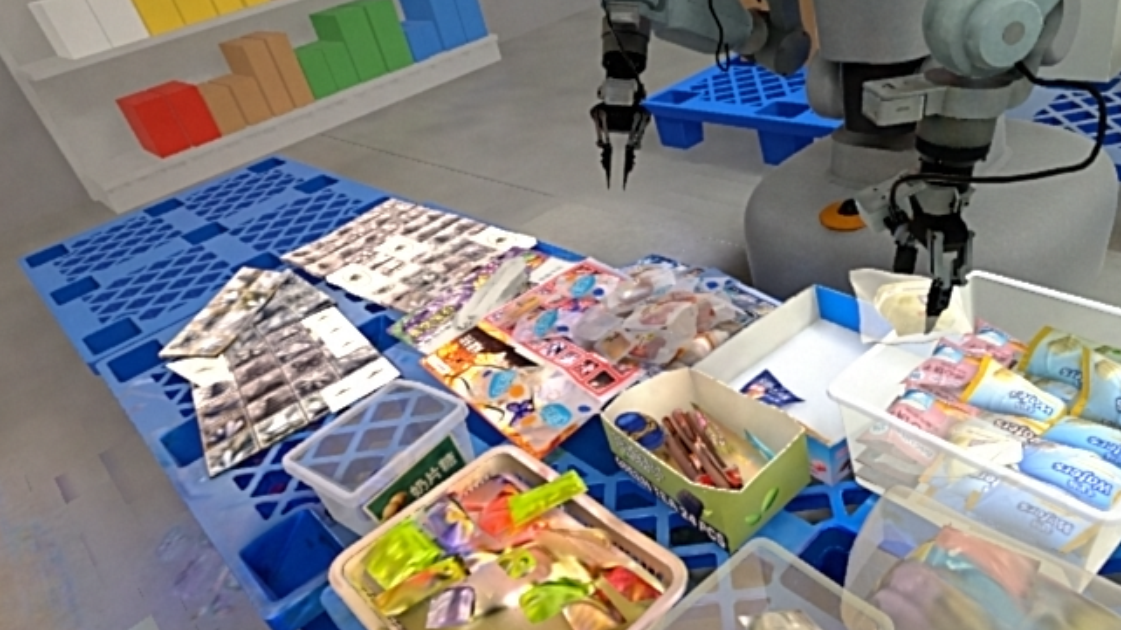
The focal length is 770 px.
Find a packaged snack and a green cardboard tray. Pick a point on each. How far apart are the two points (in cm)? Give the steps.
Packaged snack: pixel (884, 313), depth ≈ 79.0 cm
Green cardboard tray: pixel (744, 519), depth ≈ 85.5 cm
Gap in the image plane ≈ 26.1 cm
Depth gap = 85.5 − 79.0 = 6.5 cm
Total distance = √(gap in the image plane² + depth gap²) = √(26.1² + 6.5²) = 26.9 cm
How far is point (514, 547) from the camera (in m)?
0.838
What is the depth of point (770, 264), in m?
1.312
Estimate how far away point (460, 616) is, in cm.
77.3
